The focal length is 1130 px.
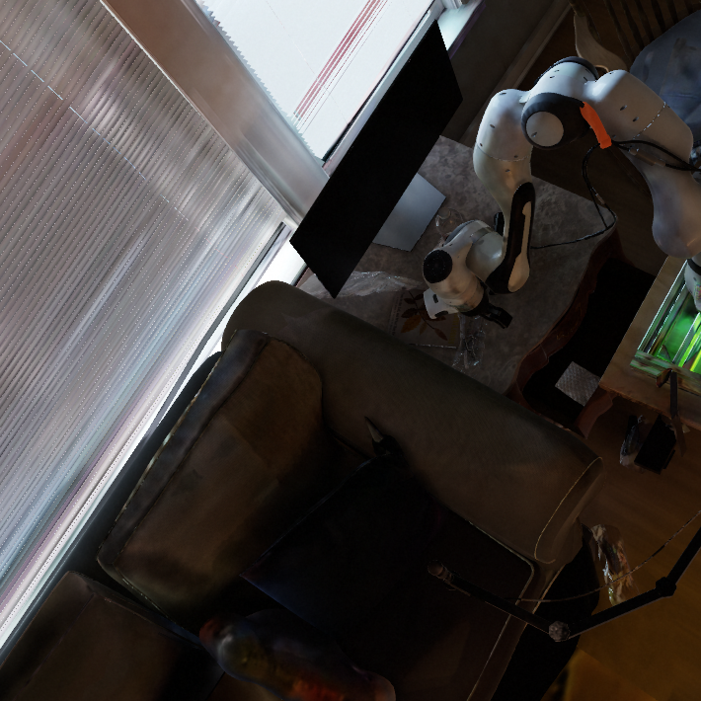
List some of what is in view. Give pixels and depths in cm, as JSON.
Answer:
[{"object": "translucent plastic wrapping", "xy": [372, 279], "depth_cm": 286.9}, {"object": "black monitor", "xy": [374, 179], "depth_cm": 269.5}, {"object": "dark pillow", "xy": [335, 585], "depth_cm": 255.2}]

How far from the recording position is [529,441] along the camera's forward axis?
8.146 feet

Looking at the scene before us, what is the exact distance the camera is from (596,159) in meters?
3.436

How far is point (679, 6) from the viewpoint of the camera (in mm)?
3524

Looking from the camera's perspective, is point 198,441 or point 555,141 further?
point 198,441

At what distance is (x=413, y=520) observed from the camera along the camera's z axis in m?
2.558

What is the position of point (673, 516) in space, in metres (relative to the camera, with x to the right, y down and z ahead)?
(0.849, 0.438, 2.998)

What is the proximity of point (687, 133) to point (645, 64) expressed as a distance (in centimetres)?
105.4

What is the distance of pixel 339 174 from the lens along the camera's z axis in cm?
254.1

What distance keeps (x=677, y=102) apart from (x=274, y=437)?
1322 mm

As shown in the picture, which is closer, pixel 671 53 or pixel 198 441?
pixel 198 441

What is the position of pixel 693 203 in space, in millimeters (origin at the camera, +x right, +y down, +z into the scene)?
(609, -260, 2050)

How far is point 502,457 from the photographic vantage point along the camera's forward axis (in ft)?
8.151

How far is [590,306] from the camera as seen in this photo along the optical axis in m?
2.953

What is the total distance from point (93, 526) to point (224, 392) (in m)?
0.510

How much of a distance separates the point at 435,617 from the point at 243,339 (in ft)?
2.648

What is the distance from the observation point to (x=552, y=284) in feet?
9.019
